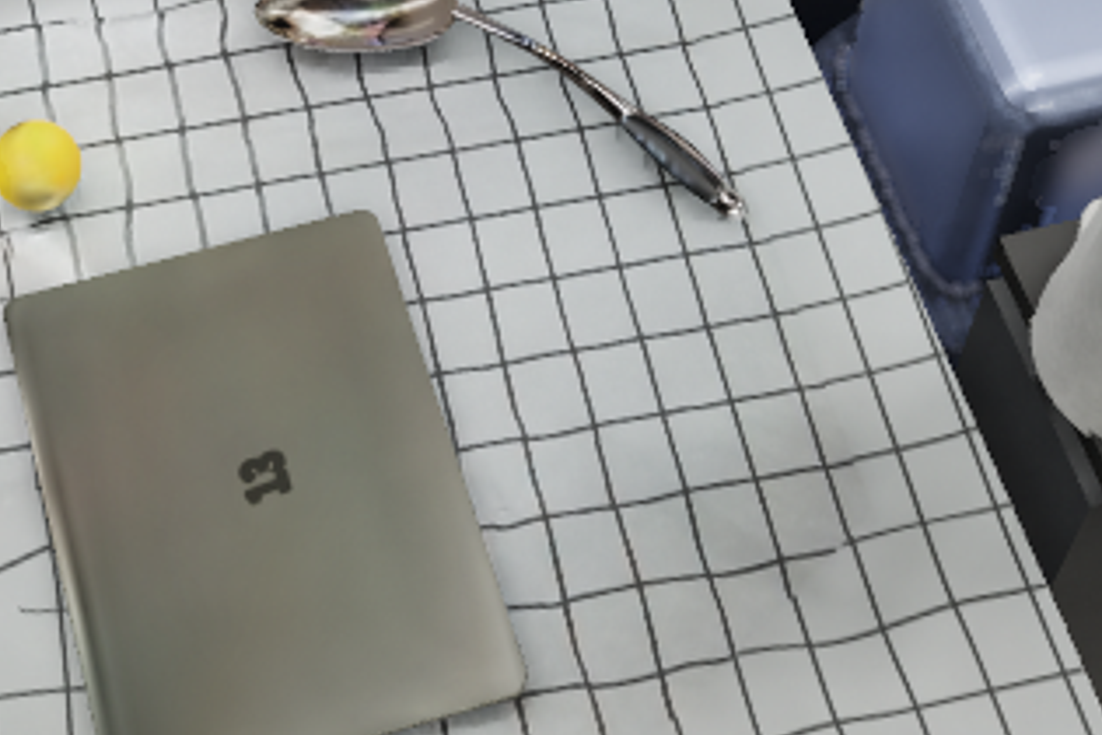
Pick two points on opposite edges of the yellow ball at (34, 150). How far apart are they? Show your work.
True span ≈ 5.2 cm
Opposite edges: (34, 119), (34, 209)
Span in pixels = 209 − 119 = 90 px
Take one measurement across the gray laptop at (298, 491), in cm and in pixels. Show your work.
True span ≈ 21.9 cm
Opposite edges: (56, 554), (454, 452)
Span in pixels = √((454 − 56)² + (554 − 452)²) = 411 px
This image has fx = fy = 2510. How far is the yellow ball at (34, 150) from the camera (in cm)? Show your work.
Depth = focal length × true span ÷ span in pixels = 2510 × 5.2 ÷ 90 = 145.0 cm
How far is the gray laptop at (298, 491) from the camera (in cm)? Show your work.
Depth = focal length × true span ÷ span in pixels = 2510 × 21.9 ÷ 411 = 133.7 cm
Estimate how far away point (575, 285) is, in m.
1.41
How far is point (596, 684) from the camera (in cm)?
128.1
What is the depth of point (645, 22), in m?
1.51
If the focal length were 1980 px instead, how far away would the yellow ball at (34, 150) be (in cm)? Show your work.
Depth = focal length × true span ÷ span in pixels = 1980 × 5.2 ÷ 90 = 114.4 cm
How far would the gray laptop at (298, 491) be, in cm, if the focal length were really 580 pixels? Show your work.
Depth = focal length × true span ÷ span in pixels = 580 × 21.9 ÷ 411 = 30.9 cm
